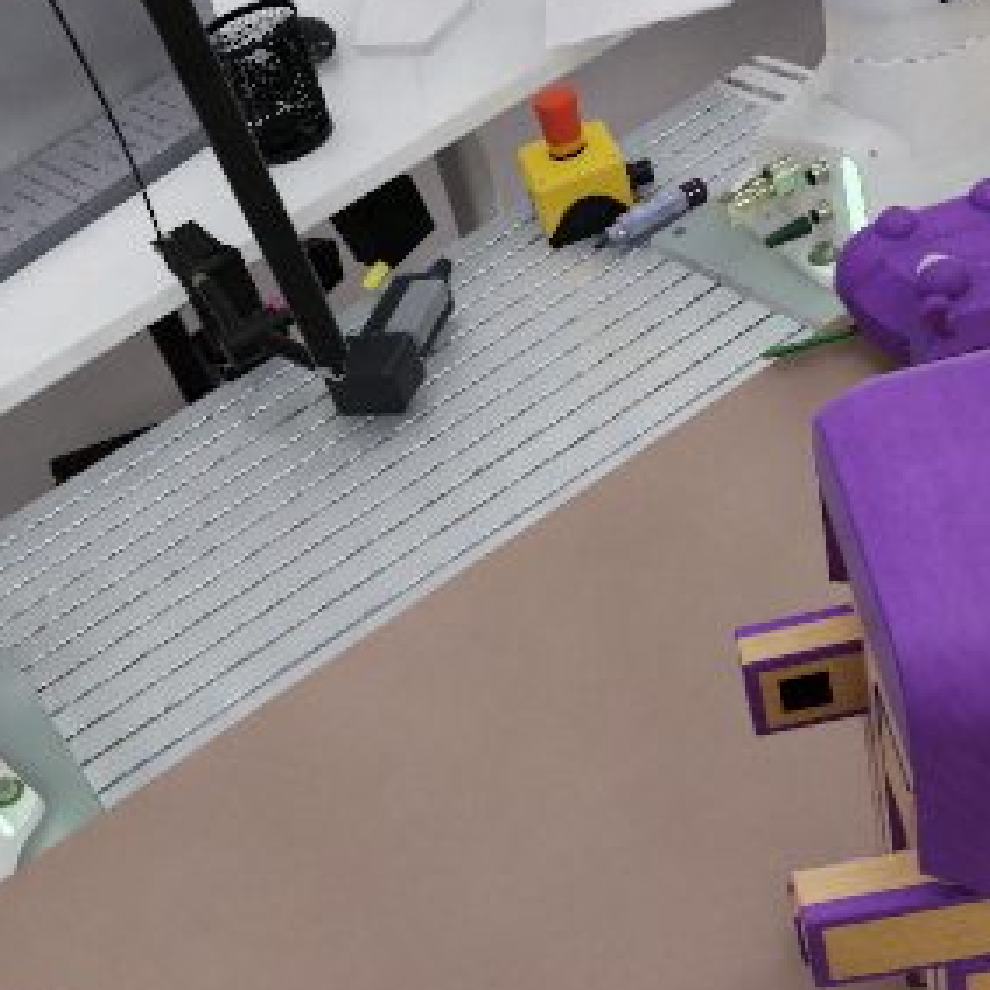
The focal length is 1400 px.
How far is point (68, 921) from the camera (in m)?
0.62
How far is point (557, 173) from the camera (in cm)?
108.8
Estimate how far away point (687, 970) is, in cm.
51.0
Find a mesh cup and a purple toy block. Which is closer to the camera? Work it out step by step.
Mesh cup: at (316, 127), depth ~ 113.0 cm
Purple toy block: at (942, 543), depth ~ 28.3 cm
Compare the depths: 28.3 < 113.0
Answer: purple toy block
